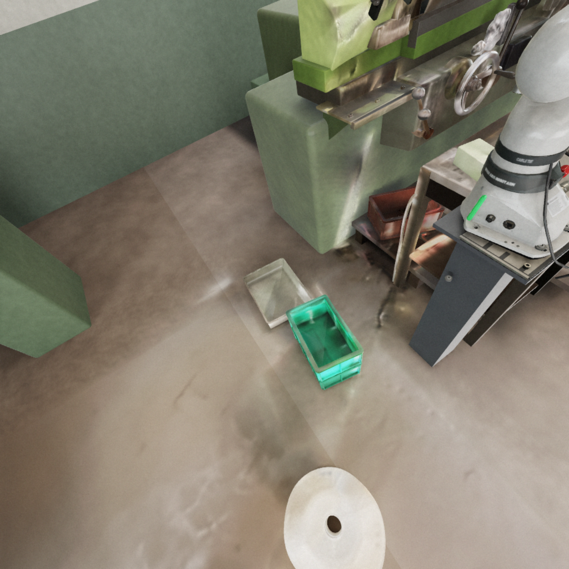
Operator: Point (548, 109) is how far from the camera, in centimeters? Return JSON.
Robot: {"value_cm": 47.9}
Operator: How far back from the lens is the control lever at (520, 3), in centimeters? Return JSON.
Robot: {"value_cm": 100.1}
Operator: If I'm looking through this camera, how far away is point (145, 478), in centimeters? Return JSON.
Robot: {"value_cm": 121.3}
Operator: Is the spool at (358, 541) at a shallower depth than the handwheel at (468, 78)? Return JSON.
Robot: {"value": true}
Operator: How far does the camera sit from the shallow rectangular tray at (283, 290), in centimeters? Return JSON.
Robot: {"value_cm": 163.4}
Operator: In this picture, how far from the camera is point (293, 548), in centimeters? Return JSON.
Robot: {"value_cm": 87.9}
Operator: Tell me if the crumpled silvery wrapping at (493, 33) is nearer to the camera than 50 centimetres. Return JSON.
Robot: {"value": false}
